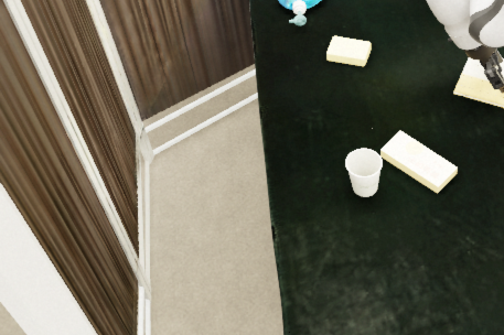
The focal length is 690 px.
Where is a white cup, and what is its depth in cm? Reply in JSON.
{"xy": [364, 183], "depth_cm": 137.3}
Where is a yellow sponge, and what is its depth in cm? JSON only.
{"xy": [350, 55], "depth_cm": 168.5}
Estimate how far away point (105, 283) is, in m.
1.638
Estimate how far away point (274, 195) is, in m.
1.444
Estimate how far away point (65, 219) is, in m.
1.422
